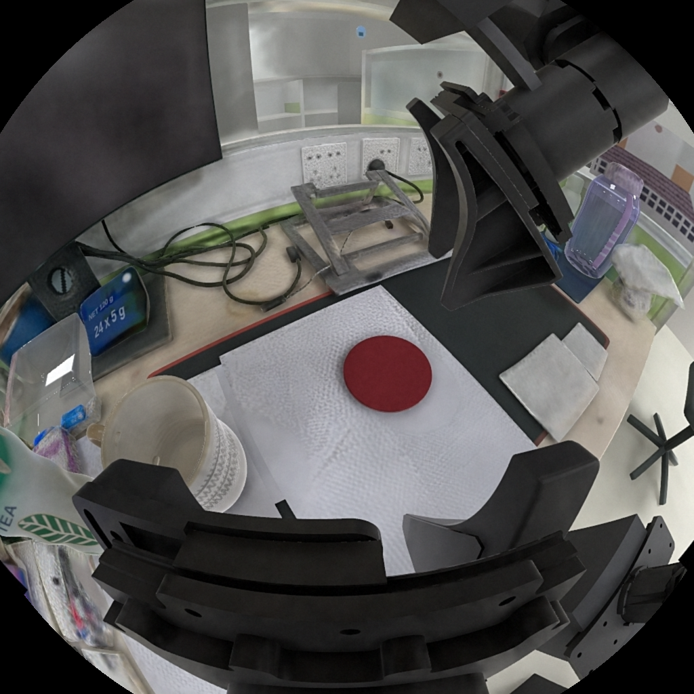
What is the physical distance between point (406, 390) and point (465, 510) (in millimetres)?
119

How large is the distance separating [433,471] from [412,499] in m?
0.030

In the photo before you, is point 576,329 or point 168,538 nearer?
point 168,538

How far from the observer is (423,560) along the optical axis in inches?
3.71

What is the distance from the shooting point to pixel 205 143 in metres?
0.266

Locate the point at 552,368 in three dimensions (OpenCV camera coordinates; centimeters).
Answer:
(24.1, 2.5, 26.8)

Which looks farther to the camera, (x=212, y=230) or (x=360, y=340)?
(x=212, y=230)

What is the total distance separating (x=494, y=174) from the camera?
81mm

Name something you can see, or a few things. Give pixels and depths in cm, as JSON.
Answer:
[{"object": "black desk mat", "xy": [518, 318], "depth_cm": 32.3}, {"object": "purple clear water bottle", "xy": [602, 223], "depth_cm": 31.3}, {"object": "red round coaster", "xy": [373, 360], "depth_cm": 27.1}, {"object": "grey metal laptop stand", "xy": [369, 210], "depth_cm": 40.5}, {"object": "small blue box", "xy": [109, 327], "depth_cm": 27.3}, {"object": "folded napkin", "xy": [558, 373], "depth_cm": 26.3}]

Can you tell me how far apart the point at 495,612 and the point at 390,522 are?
19.1 centimetres

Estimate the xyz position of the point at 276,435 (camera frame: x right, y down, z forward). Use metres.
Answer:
(-0.061, 0.077, 0.230)

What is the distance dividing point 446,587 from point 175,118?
1.371ft

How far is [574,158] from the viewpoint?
0.082 m

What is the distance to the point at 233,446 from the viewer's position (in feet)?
0.606

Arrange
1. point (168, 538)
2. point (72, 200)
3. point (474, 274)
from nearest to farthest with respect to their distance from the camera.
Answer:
1. point (168, 538)
2. point (474, 274)
3. point (72, 200)

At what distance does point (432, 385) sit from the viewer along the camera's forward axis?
0.853 ft

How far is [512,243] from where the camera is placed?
125mm

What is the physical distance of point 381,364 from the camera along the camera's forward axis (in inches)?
10.56
